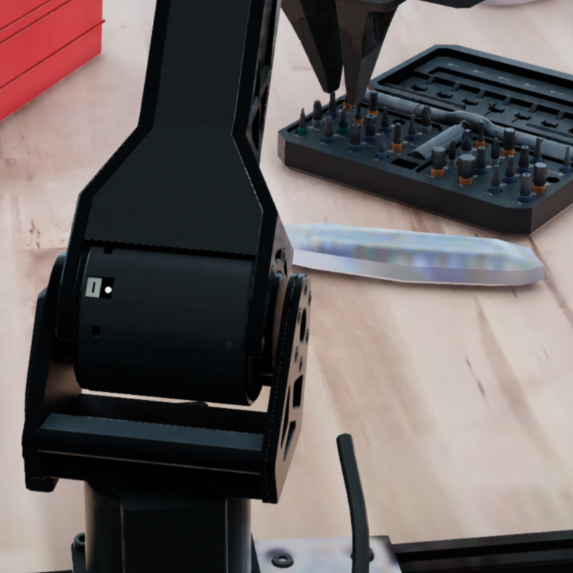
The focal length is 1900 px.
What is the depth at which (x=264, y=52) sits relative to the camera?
67.4 cm

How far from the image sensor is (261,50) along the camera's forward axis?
26.21 inches

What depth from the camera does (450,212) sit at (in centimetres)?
100.5

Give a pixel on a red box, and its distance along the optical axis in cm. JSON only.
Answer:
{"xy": [21, 8], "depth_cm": 110.2}

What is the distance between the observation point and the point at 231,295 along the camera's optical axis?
24.01 inches

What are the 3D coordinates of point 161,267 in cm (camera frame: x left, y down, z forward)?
(4.0, -0.6, 61.7)

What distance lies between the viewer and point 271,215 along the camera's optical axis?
0.621 m

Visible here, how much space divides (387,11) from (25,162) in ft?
0.744

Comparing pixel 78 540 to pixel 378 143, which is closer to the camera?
pixel 78 540

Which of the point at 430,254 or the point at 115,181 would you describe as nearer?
the point at 115,181

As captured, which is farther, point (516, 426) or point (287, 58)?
point (287, 58)

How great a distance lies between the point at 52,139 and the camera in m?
1.097

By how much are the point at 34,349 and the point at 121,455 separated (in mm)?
54

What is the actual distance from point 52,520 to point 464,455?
0.582ft

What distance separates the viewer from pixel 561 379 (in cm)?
86.9

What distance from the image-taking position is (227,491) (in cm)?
61.8

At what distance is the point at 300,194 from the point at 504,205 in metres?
0.117

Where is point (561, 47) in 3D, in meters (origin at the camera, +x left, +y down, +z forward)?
(-0.178, -0.155, 1.233)
